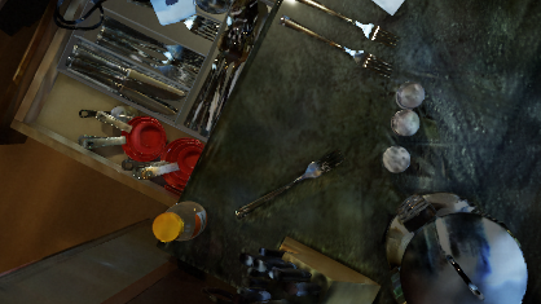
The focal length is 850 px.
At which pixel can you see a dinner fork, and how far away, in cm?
(360, 60), 143.8 cm

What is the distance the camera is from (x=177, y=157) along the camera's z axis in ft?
5.17

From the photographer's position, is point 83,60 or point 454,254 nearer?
point 454,254

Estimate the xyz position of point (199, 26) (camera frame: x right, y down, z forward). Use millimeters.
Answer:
(-133, -237, 1609)

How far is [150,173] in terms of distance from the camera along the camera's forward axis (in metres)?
1.57

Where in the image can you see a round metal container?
[485,267]

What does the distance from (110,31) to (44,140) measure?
240 millimetres

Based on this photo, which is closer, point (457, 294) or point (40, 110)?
point (457, 294)

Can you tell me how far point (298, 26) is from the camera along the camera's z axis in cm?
144.6

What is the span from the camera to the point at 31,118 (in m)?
1.62

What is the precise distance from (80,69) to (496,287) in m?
0.89

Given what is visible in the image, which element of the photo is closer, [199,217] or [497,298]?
[497,298]

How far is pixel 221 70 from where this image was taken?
5.221 feet

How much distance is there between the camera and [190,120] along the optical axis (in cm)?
161.7

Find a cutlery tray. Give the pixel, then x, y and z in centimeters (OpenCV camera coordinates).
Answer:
[133, 16], at (-26.0, -25.9, 162.7)

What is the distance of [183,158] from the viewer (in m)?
1.61

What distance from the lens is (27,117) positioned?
5.255 feet

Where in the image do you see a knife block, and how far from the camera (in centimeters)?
(322, 286), 123.5 centimeters

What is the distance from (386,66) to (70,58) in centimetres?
60.1

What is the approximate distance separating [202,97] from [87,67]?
22.2 cm

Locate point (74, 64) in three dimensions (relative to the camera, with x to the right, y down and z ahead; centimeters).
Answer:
(-36.8, -16.6, 161.1)
